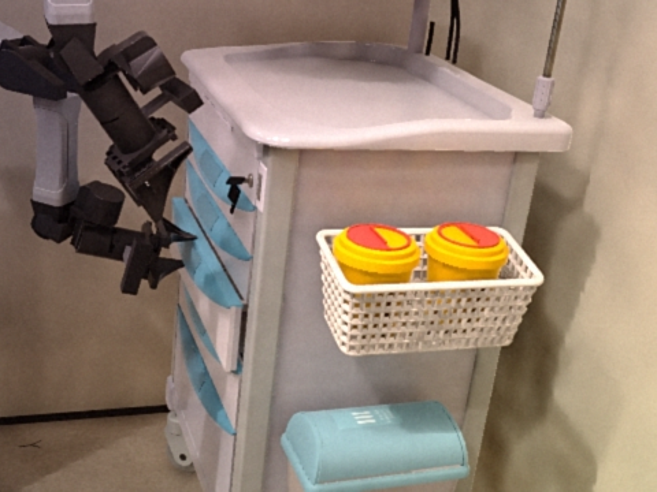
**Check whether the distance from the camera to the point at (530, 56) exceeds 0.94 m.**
yes

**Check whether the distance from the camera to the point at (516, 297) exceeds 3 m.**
no

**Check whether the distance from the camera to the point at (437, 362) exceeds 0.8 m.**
yes

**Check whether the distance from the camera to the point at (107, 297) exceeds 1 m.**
yes

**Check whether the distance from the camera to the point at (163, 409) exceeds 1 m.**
yes

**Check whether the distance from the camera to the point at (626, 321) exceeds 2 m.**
no

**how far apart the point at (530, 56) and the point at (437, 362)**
0.62 m

